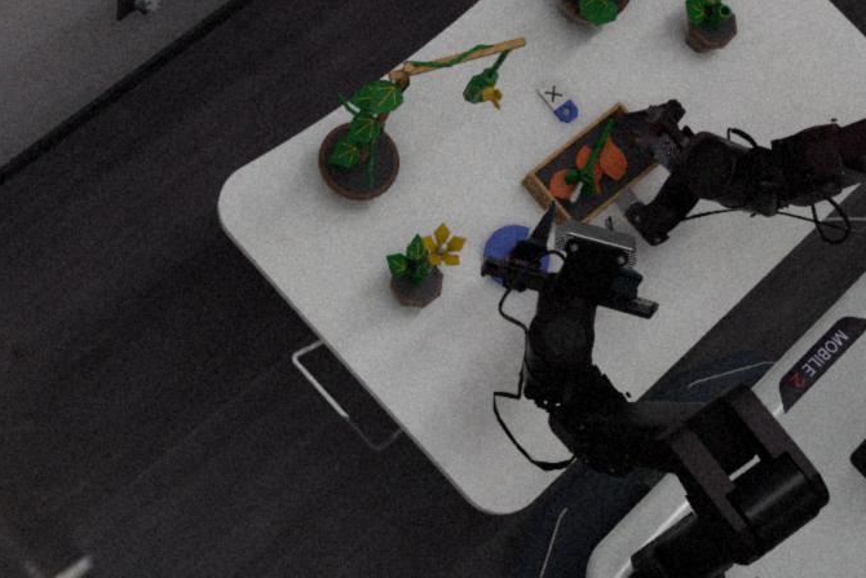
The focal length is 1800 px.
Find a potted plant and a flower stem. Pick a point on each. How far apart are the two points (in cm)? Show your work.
Potted plant: pixel (406, 270), depth ≈ 186.0 cm
Flower stem: pixel (587, 185), depth ≈ 195.9 cm
Gap across the image ≈ 21.9 cm
Depth gap = 195.9 − 186.0 = 9.9 cm
Straight-line distance = √(gap across the image² + depth gap²) = √(21.9² + 9.9²) = 24.0 cm
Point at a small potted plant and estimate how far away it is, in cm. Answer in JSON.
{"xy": [702, 30], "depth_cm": 201.5}
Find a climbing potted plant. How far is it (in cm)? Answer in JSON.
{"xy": [369, 166], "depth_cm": 180.8}
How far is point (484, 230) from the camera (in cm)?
194.6
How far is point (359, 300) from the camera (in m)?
1.900
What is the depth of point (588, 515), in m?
2.403
